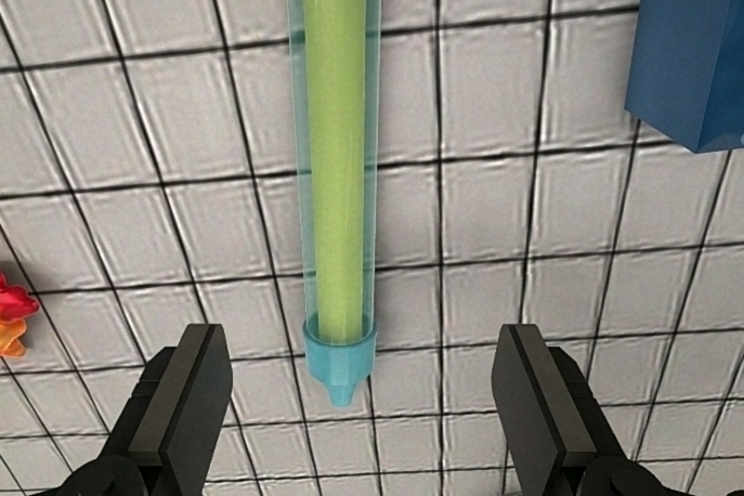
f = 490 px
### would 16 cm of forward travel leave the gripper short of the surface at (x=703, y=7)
no

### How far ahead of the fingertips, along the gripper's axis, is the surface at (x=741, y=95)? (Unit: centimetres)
5.5 cm

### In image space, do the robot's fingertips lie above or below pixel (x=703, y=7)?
below

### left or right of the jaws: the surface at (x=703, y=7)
right

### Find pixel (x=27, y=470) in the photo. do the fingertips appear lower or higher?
higher

